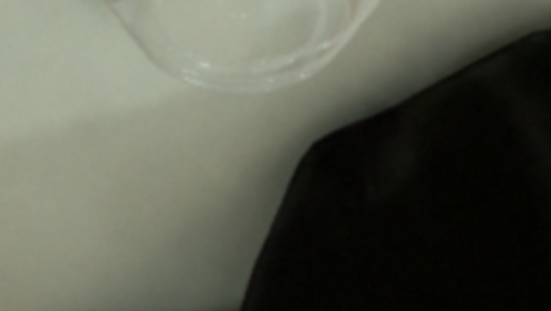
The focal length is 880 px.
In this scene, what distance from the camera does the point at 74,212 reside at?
26.7cm

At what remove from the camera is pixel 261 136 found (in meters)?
0.252

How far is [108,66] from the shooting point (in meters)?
0.235

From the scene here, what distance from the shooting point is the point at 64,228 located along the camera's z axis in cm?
27.1

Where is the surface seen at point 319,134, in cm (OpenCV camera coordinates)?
(1.2, -0.6, 25.2)

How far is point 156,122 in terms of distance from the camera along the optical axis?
0.811 ft

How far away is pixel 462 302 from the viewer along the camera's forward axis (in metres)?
0.235

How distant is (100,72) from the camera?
23.6cm

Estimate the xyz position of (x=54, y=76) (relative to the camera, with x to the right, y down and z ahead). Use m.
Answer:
(-0.061, -0.021, 0.236)

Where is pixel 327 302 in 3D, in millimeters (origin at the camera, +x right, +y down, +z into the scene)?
(13, 37, 230)

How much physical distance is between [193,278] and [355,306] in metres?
0.071

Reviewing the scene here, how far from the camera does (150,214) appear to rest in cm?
26.8

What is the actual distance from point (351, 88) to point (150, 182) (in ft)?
0.217

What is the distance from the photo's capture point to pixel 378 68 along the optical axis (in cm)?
23.9
